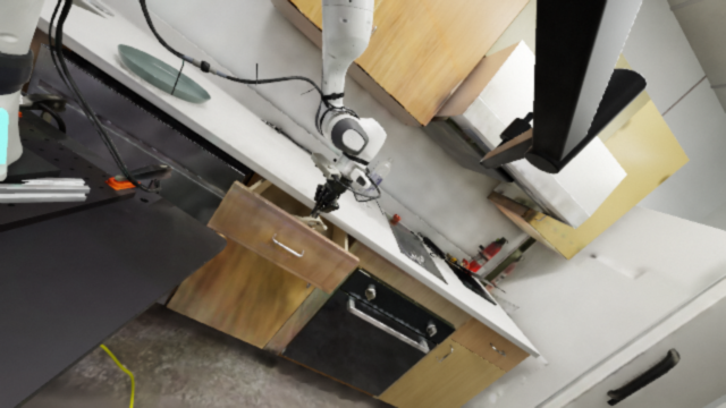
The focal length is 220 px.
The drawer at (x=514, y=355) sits 47.9 in from the camera.
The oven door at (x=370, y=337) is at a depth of 41.8 in.
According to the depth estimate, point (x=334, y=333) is 40.8 in from the camera.
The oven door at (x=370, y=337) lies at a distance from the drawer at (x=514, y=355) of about 32.5 in.
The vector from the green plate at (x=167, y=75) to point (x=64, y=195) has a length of 28.8 in.
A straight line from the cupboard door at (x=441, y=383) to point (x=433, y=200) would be 42.3 in long.
